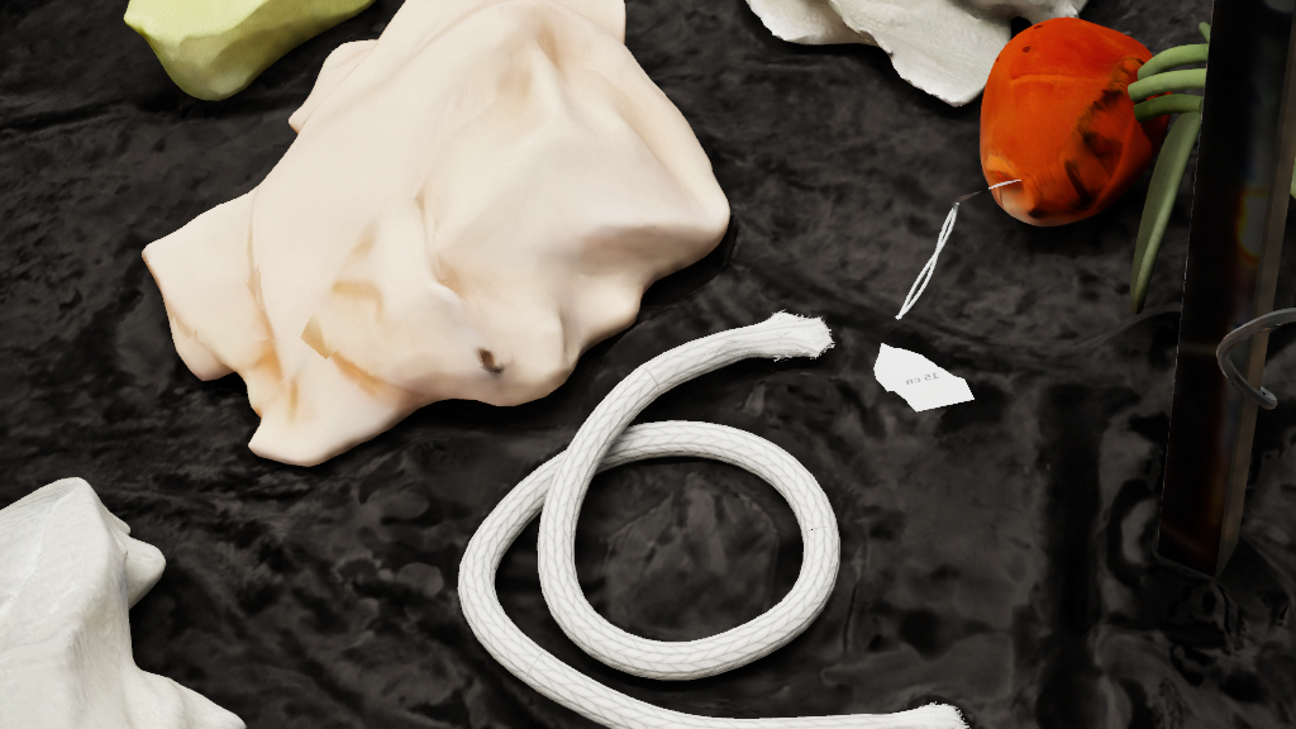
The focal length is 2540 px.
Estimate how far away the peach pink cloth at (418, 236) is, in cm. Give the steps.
Actual span ≈ 21.2 cm
Opposite edges: (207, 380), (650, 79)
Span in pixels = √((650 - 207)² + (380 - 79)²) = 536 px
Depth = focal length × actual span / span in pixels = 2540 × 21.2 / 536 = 100.5 cm
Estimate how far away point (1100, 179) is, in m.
0.961
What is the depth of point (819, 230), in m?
1.014
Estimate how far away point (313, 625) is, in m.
0.926
